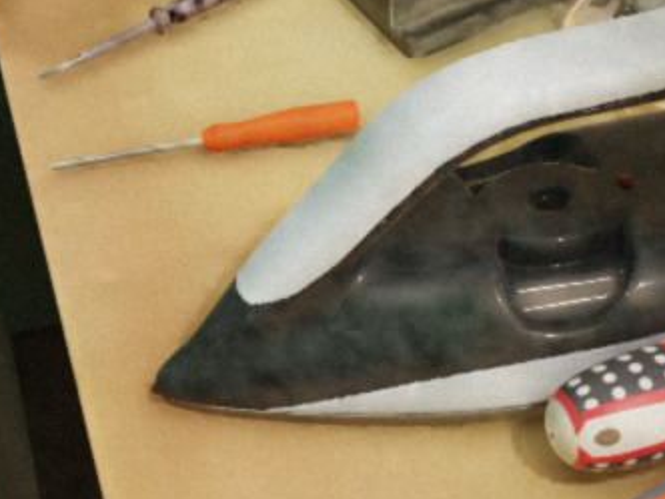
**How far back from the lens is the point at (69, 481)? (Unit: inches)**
63.1

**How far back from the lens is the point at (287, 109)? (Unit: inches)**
27.3

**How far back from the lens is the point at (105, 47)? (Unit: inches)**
29.4

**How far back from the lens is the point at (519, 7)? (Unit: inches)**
29.0

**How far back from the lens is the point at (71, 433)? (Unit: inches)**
64.8

